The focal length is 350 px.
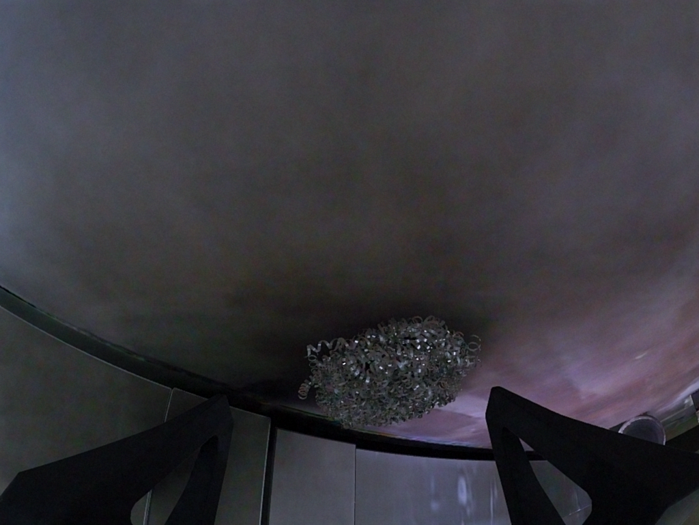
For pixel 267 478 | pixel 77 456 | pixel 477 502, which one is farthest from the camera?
pixel 477 502

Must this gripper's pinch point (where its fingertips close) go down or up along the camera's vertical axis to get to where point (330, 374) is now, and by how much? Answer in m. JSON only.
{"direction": "up", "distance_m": 0.018}

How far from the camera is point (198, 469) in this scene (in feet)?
0.287

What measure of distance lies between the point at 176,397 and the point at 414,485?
0.153m

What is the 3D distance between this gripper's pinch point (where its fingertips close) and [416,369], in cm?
3.5

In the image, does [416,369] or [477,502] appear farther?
[477,502]

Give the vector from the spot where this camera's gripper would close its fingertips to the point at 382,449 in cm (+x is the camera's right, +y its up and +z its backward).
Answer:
(2.0, -8.2, -11.1)

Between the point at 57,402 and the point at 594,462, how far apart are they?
0.170m

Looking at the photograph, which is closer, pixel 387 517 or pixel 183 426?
pixel 183 426

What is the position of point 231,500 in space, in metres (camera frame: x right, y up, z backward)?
(-0.049, -0.100, -0.116)

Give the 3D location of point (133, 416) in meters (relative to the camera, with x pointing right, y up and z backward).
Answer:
(-0.089, -0.063, -0.114)

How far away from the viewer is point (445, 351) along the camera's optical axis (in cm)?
9.4

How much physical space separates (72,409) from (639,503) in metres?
0.172

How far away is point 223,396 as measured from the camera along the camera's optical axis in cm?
10.4

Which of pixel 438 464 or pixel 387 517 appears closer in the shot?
pixel 387 517

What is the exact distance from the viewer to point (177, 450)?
0.071 m

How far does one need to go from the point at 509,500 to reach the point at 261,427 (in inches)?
4.34

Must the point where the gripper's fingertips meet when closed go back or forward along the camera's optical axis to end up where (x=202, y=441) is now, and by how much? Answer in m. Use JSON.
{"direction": "back", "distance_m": 0.024}

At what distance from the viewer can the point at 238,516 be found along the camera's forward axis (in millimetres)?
113

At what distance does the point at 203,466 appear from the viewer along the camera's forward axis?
0.291ft

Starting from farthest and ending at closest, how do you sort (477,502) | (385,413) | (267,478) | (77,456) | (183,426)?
(477,502) > (267,478) > (385,413) > (183,426) > (77,456)

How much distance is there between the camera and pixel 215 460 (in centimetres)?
9.1

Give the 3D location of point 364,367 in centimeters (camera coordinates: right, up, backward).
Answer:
(0.4, -2.8, -8.9)

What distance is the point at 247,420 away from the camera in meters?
0.143

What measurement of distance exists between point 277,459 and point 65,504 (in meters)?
0.119

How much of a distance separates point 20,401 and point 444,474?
0.809 feet

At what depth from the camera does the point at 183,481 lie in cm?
10.9
